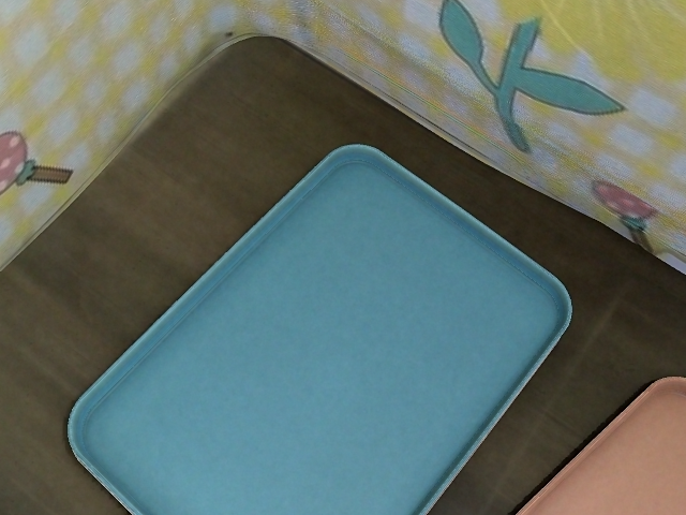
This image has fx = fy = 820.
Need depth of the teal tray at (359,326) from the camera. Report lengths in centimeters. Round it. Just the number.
58
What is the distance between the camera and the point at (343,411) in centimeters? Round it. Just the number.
55
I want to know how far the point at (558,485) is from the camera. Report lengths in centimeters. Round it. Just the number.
55
